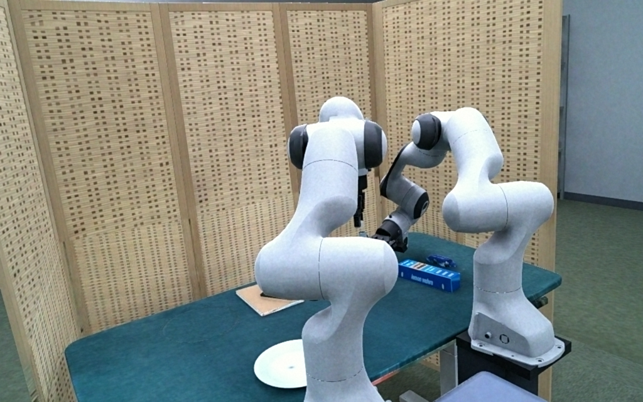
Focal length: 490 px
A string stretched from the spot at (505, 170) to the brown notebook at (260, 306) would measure 3 ft.
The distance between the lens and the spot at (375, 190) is 8 ft.
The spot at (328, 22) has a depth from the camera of 7 ft.
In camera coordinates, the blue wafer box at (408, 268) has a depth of 5 ft.
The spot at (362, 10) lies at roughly 7 ft from the camera.
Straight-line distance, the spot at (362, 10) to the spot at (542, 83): 3 ft.
